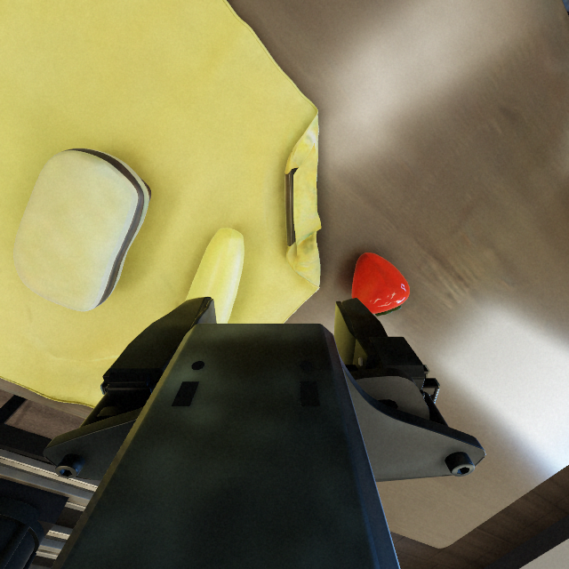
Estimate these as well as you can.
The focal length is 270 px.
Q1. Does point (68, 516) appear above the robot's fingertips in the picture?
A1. no

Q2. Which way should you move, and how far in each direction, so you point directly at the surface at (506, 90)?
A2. right by 15.2 centimetres and up by 10.7 centimetres

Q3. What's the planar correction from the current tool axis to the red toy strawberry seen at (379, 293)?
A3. right by 6.9 centimetres and down by 1.7 centimetres

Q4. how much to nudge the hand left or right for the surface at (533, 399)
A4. right by 29.6 centimetres

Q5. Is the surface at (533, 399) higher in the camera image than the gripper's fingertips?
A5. no

